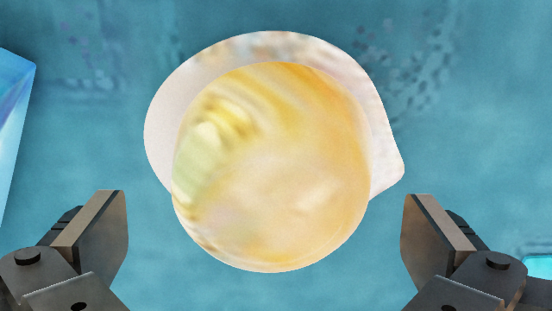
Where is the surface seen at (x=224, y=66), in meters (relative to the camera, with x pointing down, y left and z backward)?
(-0.032, 0.019, -0.177)

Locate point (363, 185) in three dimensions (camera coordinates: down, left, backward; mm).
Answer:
(10, -28, -158)

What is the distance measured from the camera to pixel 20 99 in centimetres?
17.4

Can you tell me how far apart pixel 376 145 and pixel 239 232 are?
0.069 meters

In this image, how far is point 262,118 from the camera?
146mm

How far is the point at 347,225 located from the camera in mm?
159

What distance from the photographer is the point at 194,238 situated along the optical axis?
0.531ft

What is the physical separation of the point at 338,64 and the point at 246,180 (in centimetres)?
5.9

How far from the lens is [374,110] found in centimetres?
18.6

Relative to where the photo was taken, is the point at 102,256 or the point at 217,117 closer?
the point at 102,256

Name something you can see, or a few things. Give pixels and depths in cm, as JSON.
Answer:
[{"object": "round container", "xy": [257, 179], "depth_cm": 14.8}]

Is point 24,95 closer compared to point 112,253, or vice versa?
point 112,253

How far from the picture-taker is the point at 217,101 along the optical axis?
15.8 cm

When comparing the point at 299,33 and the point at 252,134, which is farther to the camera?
the point at 299,33

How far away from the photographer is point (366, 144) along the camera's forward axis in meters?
0.165

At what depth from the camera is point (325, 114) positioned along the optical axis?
15.2cm

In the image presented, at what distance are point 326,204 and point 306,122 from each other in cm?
2.7
